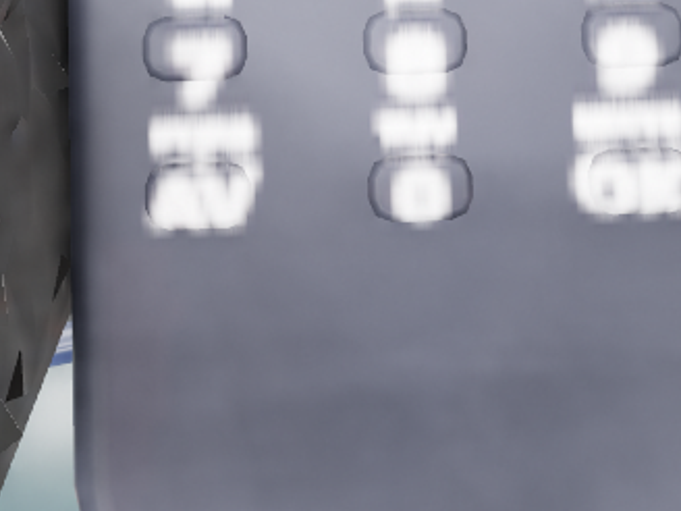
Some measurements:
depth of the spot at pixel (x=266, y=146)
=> 7.2 centimeters
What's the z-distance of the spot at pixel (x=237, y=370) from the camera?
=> 7.3 centimeters
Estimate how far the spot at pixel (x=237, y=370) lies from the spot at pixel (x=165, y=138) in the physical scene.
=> 1.6 centimeters
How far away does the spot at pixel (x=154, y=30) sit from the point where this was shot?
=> 7.2 centimeters
